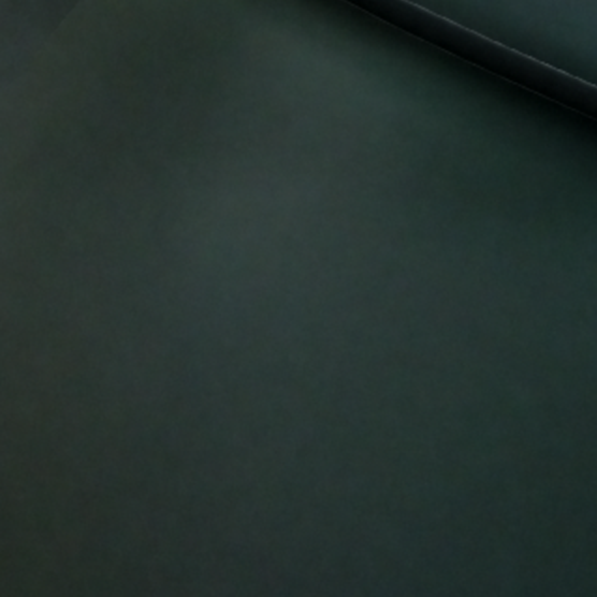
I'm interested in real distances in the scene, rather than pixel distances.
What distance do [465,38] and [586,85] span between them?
32 millimetres

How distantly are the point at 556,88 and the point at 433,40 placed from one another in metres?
0.03

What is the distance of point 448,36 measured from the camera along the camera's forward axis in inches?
11.31

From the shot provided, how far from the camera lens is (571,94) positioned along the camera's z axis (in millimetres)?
278

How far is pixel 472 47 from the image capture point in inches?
11.23

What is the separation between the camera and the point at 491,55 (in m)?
0.28

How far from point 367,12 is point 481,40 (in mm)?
32

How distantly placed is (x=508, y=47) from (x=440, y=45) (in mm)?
17

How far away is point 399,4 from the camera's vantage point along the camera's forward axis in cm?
29.1

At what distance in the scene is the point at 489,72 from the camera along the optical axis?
0.29 m

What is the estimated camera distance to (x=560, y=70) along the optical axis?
0.28m

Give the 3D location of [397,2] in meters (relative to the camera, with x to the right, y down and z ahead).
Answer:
(0.025, -0.075, 0.292)

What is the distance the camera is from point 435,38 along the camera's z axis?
0.949 feet

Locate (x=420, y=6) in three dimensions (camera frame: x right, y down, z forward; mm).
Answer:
(31, -74, 292)

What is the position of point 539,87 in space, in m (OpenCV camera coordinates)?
(0.059, -0.051, 0.281)

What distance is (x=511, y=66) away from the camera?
282 millimetres

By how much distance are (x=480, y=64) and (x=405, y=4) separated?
25mm
